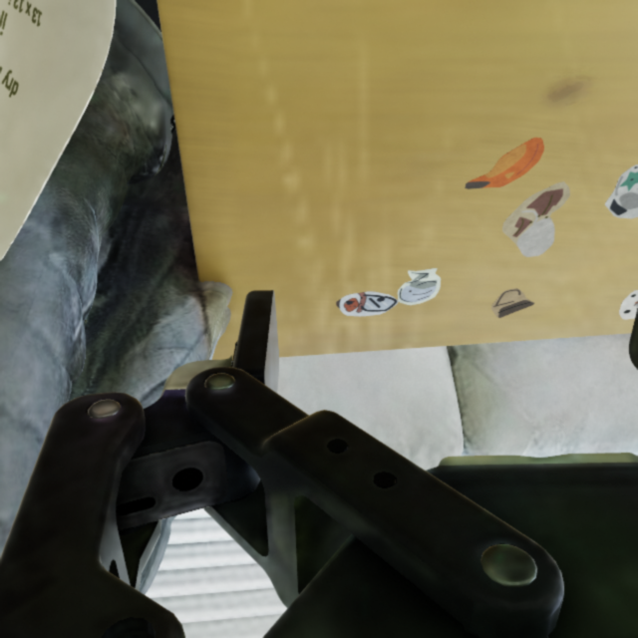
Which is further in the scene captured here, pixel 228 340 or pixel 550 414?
pixel 550 414

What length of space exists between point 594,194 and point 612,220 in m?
0.046

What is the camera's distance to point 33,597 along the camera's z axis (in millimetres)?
75

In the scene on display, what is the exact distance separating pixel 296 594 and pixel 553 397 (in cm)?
163.8

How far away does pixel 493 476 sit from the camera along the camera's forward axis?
0.307 feet

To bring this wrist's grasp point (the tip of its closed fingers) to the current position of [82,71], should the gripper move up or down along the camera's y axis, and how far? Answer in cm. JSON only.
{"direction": "up", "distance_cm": 12.6}

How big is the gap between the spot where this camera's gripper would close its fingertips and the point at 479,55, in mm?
291

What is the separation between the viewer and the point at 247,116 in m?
0.424

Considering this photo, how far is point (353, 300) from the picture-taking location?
24.55 inches

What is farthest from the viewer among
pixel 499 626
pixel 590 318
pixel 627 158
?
pixel 590 318

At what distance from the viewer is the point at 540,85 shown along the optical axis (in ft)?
1.411

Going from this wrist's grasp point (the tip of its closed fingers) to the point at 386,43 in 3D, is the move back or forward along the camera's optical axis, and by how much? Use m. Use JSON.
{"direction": "forward", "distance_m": 0.222}

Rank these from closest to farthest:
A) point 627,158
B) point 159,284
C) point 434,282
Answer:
point 627,158
point 159,284
point 434,282

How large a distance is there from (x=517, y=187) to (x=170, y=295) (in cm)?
29.7

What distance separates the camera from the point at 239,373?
0.113 meters

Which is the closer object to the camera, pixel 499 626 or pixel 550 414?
pixel 499 626

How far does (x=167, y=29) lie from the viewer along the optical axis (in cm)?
36.6

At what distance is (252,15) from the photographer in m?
0.365

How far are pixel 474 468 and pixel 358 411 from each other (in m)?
1.408

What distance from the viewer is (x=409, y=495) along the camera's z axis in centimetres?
8.1

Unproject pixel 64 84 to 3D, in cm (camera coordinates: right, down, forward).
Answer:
(-13.9, -12.8, 36.0)

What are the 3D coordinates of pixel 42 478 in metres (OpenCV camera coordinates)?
(-0.039, 0.022, 0.092)

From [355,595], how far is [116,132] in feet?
1.553

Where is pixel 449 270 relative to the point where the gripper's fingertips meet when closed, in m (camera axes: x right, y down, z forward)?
(0.086, -0.038, 0.431)

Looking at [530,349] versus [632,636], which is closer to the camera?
[632,636]

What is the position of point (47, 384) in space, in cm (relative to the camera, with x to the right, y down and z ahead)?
(-17.7, 4.3, 43.0)

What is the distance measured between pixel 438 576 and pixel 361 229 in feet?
1.557
